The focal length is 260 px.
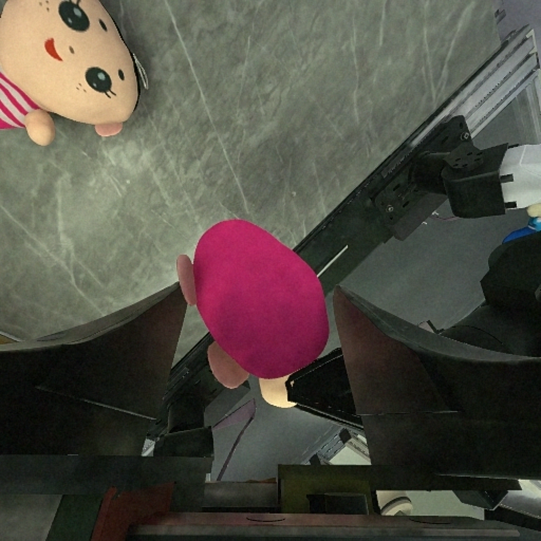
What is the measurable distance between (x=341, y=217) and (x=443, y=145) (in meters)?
0.20

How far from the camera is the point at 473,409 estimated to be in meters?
0.05

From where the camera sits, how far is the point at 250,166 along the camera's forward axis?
39.4 cm

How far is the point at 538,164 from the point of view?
28.6 cm

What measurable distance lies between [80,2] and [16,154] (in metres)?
0.19

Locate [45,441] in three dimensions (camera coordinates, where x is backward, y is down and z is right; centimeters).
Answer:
(-6.2, 4.1, -5.4)

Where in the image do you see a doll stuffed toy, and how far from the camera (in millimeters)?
(262,299), 119 millimeters

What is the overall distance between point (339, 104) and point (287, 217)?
187mm

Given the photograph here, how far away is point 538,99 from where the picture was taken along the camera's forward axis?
1.621 feet

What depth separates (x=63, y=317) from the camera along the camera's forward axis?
0.40m

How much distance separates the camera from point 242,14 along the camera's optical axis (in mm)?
323

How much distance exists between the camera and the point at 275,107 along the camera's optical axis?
37.3cm

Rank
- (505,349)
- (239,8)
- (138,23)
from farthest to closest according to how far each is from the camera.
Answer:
1. (239,8)
2. (138,23)
3. (505,349)

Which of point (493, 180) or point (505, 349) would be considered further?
point (493, 180)

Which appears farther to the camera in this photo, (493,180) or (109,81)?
(493,180)

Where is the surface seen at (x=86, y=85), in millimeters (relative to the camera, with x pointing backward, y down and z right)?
(-243, -175, -174)

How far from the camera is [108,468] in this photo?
26mm

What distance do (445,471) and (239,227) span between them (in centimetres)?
11.5
